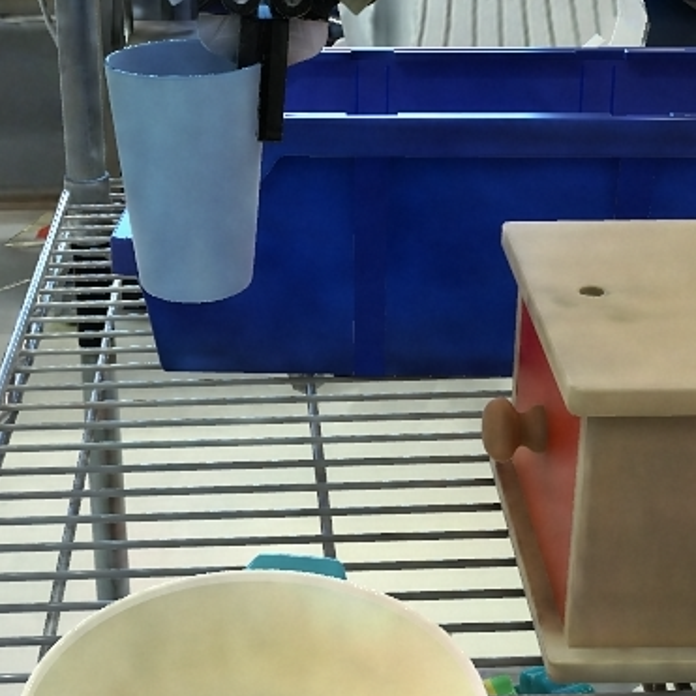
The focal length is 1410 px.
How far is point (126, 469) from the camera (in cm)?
60.9
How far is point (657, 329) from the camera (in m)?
0.47
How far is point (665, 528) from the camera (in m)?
0.45
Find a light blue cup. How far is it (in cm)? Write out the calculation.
Position in the image: (192, 205)
Edges: (182, 39), (188, 301)
Span in the image = √((188 − 182)² + (301 − 39)²) = 262 px
Physical span ≈ 8.4 cm
Distance = focal length × physical span / span in the image = 1410 × 8.4 / 262 = 45.2 cm
